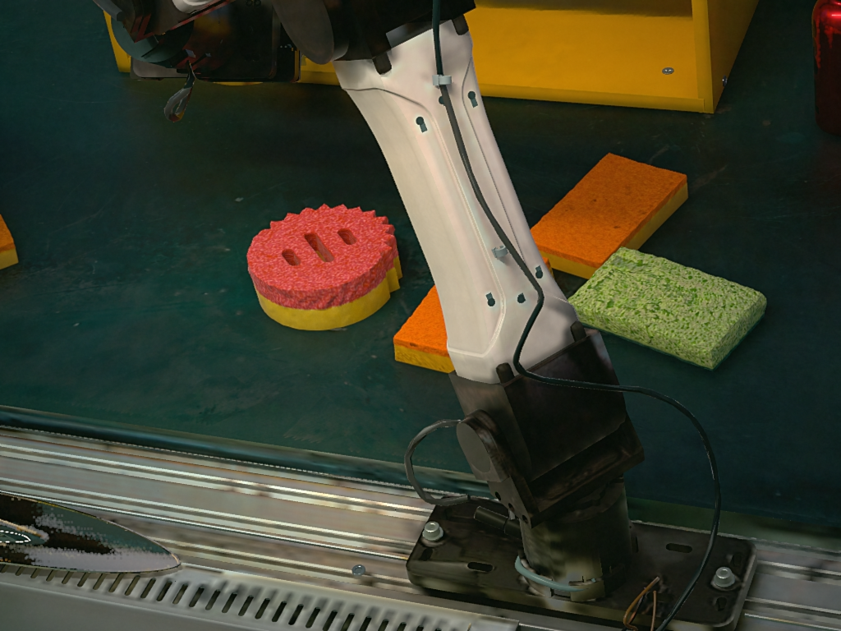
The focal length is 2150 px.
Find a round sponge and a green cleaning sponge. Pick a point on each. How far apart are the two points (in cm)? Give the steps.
Round sponge: pixel (337, 269), depth ≈ 148.8 cm
Green cleaning sponge: pixel (667, 288), depth ≈ 144.9 cm
Offset in the image plane ≈ 22.4 cm
Depth offset = 148.8 − 144.9 = 3.9 cm
Distance = √(offset in the image plane² + depth offset²) = √(22.4² + 3.9²) = 22.7 cm
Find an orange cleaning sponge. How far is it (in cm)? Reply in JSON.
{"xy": [606, 223], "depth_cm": 151.6}
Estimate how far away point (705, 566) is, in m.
1.25
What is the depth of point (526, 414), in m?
1.18
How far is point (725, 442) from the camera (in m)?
1.35
